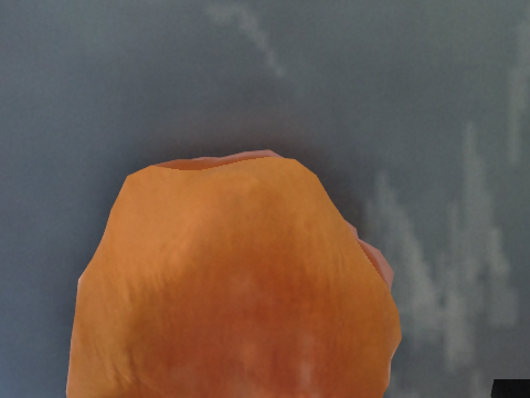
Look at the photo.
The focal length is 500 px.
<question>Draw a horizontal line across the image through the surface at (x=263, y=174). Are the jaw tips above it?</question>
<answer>No.</answer>
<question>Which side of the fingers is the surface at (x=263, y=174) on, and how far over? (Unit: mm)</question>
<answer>6 millimetres to the right.</answer>
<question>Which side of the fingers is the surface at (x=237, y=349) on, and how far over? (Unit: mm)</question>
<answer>1 millimetre to the right.</answer>
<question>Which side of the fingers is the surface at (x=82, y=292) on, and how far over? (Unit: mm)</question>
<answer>31 millimetres to the left.</answer>
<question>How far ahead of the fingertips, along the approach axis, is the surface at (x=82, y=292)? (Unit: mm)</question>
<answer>Approx. 18 millimetres.</answer>
